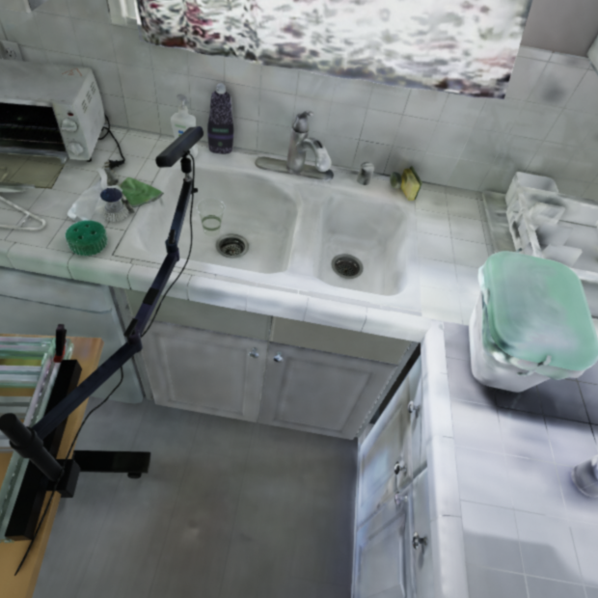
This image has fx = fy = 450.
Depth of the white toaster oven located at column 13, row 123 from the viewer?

140 cm

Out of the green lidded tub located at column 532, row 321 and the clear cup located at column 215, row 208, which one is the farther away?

The clear cup

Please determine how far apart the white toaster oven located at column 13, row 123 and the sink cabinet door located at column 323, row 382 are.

129 cm

